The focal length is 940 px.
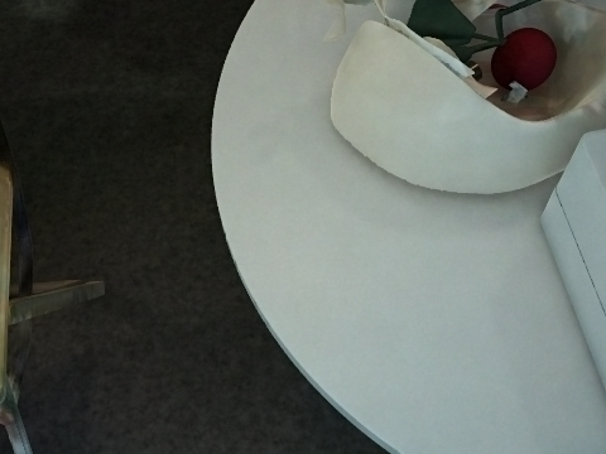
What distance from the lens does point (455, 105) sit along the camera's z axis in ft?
3.179

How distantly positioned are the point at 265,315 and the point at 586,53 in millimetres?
482

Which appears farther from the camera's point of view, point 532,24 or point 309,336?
point 532,24

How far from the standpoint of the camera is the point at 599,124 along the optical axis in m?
1.013

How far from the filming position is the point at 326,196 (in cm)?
107.1

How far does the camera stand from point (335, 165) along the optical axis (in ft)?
3.586

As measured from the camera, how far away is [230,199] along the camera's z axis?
1076 mm

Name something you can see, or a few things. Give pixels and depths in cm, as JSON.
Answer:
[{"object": "red toy plant", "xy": [518, 73], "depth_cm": 108.4}]

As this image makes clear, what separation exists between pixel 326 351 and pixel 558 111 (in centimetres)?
39.6

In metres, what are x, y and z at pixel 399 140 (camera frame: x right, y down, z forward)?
(0.104, -0.093, 1.017)

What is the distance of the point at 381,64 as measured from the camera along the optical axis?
100.9 centimetres

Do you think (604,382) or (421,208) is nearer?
(604,382)

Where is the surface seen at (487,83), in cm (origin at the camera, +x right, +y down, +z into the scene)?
(22.3, -17.3, 113.9)

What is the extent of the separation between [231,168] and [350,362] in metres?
0.281

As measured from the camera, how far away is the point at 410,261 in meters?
1.020

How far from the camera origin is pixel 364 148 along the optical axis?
1.074 m

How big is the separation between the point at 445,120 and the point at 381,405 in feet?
0.979
